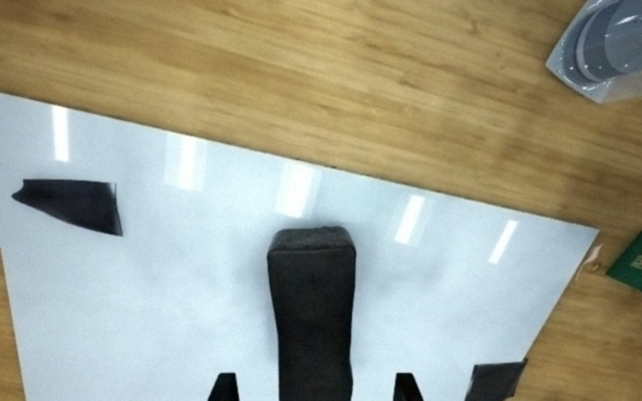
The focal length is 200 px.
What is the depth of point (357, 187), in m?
0.129
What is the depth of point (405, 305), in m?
0.151
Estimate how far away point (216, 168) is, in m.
0.124
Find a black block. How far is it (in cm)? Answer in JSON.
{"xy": [322, 321], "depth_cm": 11.8}
